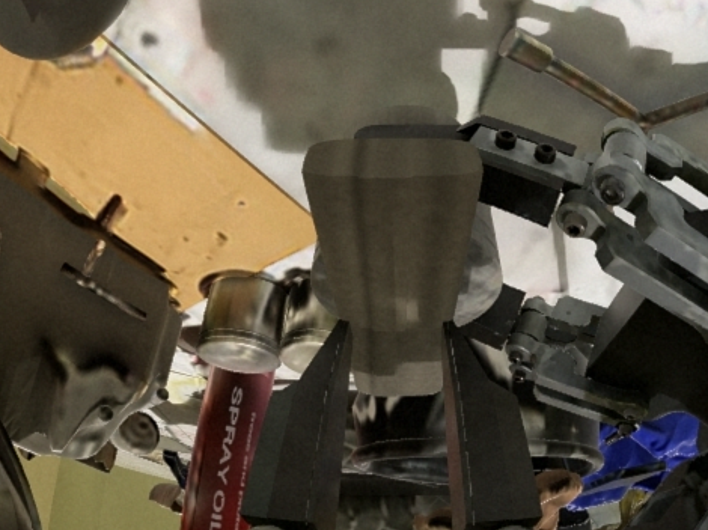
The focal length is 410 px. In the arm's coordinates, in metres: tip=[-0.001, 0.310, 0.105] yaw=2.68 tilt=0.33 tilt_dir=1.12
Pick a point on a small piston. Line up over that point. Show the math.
Small piston: at (247, 347)
Spot straight below the gripper: (396, 304)
Error right in the image: about -0.096 m
Error up in the image: about -0.125 m
Image right, in the arm's axes = (cos(yaw), sin(yaw)) = (cos(2.68), sin(2.68)) = (-0.895, 0.445)
Image up, in the arm's axes = (-sin(yaw), cos(yaw)) = (-0.445, -0.895)
Move = error right * image right + error up * image up = -0.096 * (-0.895, 0.445) + (-0.125) * (-0.445, -0.895) = (0.142, 0.069) m
Target = tip + move = (-0.001, 0.310) + (0.142, 0.069) = (0.141, 0.379) m
Distance to move = sqrt(0.142^2 + 0.069^2) = 0.158 m
Already lined up (within 0.02 m)? 0.158 >= 0.02, so no
